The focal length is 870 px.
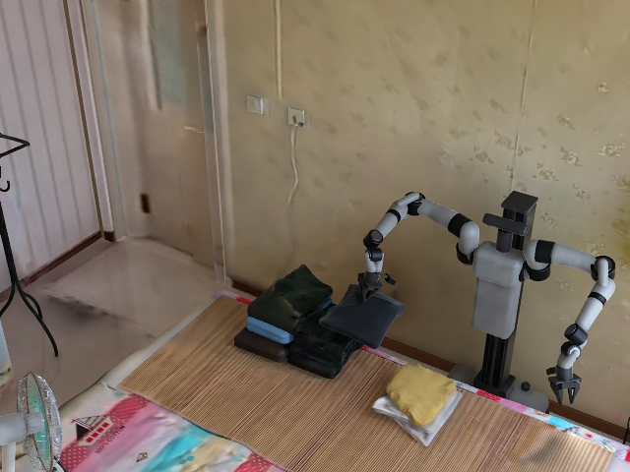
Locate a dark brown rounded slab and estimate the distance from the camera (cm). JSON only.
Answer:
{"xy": [264, 350], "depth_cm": 364.9}

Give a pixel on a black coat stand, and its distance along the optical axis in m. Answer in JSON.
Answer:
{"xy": [4, 240], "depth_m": 4.261}

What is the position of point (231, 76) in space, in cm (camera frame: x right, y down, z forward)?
(-41.0, -78.8, 428.6)

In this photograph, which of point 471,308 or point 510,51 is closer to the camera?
point 510,51

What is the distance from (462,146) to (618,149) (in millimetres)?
664

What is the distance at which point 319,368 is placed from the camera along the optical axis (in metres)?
3.557

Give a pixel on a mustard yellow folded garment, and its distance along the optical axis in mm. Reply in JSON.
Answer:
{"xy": [418, 396], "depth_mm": 3346}

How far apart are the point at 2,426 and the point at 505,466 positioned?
1768 mm

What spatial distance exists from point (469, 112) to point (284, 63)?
36.72 inches

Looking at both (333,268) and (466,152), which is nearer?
(466,152)

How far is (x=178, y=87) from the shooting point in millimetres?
4647

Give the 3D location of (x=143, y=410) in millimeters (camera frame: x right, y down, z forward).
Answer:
(-674, 685, 3412)

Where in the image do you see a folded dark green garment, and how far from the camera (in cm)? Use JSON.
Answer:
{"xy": [303, 288], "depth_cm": 375.1}

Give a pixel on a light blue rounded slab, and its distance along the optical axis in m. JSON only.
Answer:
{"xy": [251, 323], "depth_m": 3.711}

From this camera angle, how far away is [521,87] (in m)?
3.486

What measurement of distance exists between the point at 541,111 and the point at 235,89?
1559 mm

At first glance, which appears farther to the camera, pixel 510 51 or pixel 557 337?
pixel 557 337

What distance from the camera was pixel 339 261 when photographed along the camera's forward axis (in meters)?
4.477

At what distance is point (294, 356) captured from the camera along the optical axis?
3617 mm

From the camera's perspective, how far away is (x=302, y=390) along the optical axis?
3.524m

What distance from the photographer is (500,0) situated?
11.039 ft

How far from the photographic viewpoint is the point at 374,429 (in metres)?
3.344

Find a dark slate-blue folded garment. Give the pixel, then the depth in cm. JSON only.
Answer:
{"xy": [370, 326], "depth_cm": 340.2}
